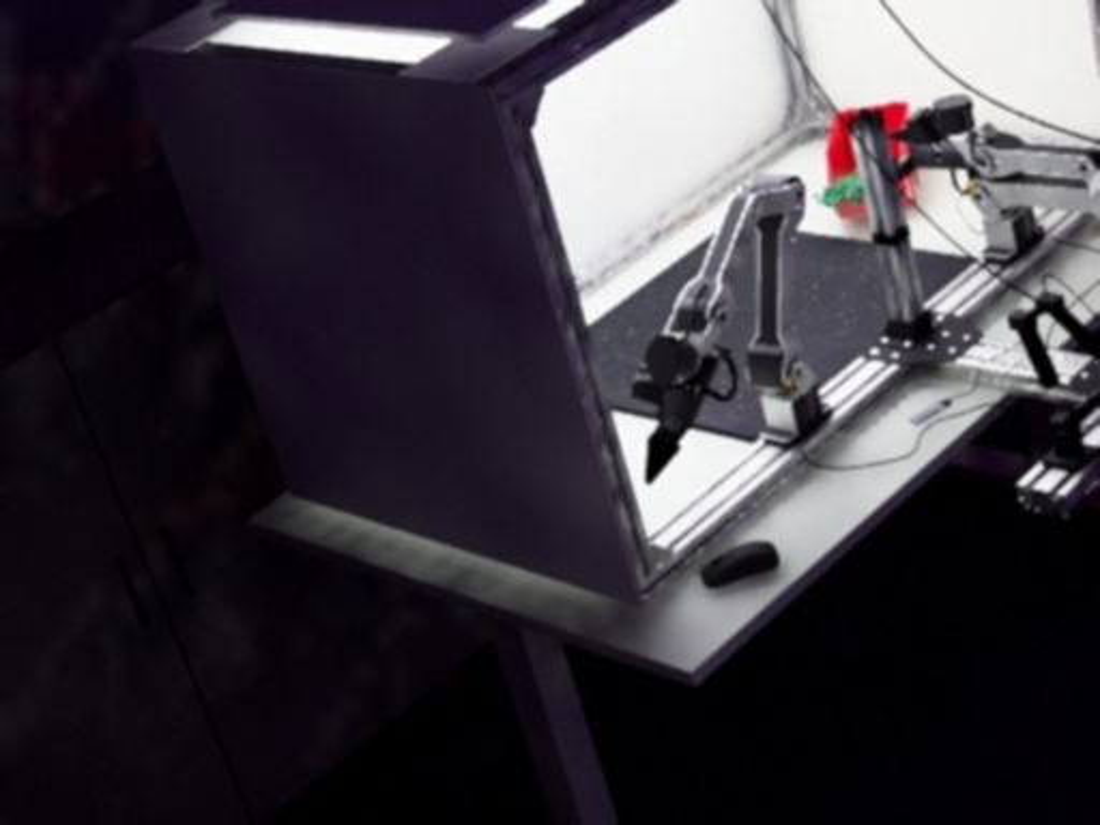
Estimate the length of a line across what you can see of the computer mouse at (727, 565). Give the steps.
Actual span ≈ 11.5 cm
Endpoints: (700, 574), (777, 551)
Apparent span = √((777 - 700)² + (574 - 551)²) = 80 px
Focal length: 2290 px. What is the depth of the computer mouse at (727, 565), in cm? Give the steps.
Depth = focal length · actual span / apparent span = 2290 · 11.5 / 80 = 329.2 cm
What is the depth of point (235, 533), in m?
4.081
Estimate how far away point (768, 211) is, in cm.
333.2
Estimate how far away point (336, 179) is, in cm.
323.0
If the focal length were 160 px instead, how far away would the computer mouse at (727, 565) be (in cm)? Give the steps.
Depth = focal length · actual span / apparent span = 160 · 11.5 / 80 = 23.0 cm
